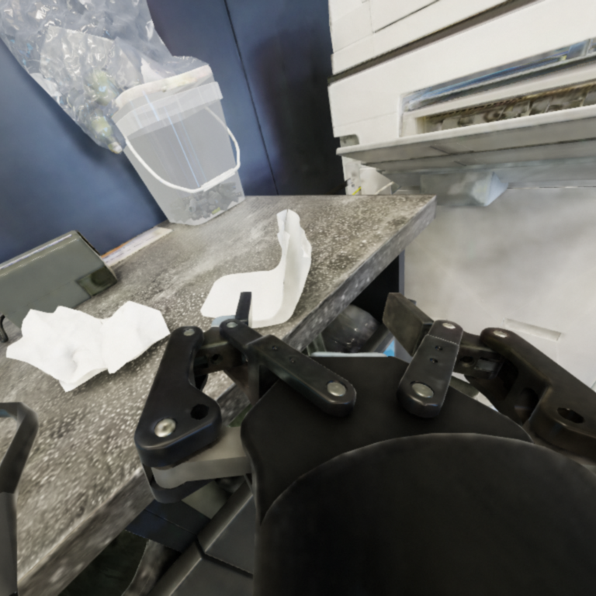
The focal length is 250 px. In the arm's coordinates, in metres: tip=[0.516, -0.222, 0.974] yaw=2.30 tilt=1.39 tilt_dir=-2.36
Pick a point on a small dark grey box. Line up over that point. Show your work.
Small dark grey box: pixel (32, 282)
Where the gripper would land: (379, 552)
Gap right in the picture ≈ -0.401 m
Gap up in the picture ≈ 0.180 m
Picture right, in the arm's axes = (cos(yaw), sin(yaw)) = (cos(2.30), sin(2.30)) = (-0.666, 0.746)
Picture up, in the arm's axes = (-sin(yaw), cos(yaw)) = (-0.746, -0.666)
Move = gap right * picture right + gap up * picture up = -0.401 * (-0.666, 0.746) + 0.180 * (-0.746, -0.666) = (0.133, -0.419) m
Target = tip + move = (0.516, -0.222) + (0.133, -0.419) = (0.649, -0.641) m
Length of the move = sqrt(0.133^2 + (-0.419)^2) = 0.440 m
Lined up to begin with (within 0.02 m)? 0.440 >= 0.02, so no
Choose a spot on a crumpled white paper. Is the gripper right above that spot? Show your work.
Crumpled white paper: pixel (46, 348)
Where the gripper would land: (379, 552)
Gap right in the picture ≈ -0.253 m
Gap up in the picture ≈ 0.020 m
Picture right, in the arm's axes = (cos(yaw), sin(yaw)) = (cos(2.30), sin(2.30)) = (-0.666, 0.746)
Picture up, in the arm's axes = (-sin(yaw), cos(yaw)) = (-0.746, -0.666)
Move = gap right * picture right + gap up * picture up = -0.253 * (-0.666, 0.746) + 0.020 * (-0.746, -0.666) = (0.154, -0.202) m
Target = tip + move = (0.516, -0.222) + (0.154, -0.202) = (0.670, -0.424) m
Length of the move = sqrt(0.154^2 + (-0.202)^2) = 0.254 m
Lined up (within 0.02 m)? 0.254 >= 0.02, so no
